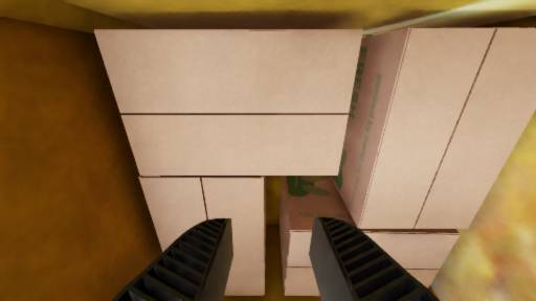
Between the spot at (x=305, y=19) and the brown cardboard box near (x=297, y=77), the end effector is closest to the brown cardboard box near (x=297, y=77).
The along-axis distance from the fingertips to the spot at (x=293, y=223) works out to 95 mm.
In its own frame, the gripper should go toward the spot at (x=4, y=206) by 134 mm to the left and 5 mm up.
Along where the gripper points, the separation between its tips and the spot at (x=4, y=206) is 11 mm.
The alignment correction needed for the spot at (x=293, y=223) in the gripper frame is 26 mm to the right and 85 mm down.
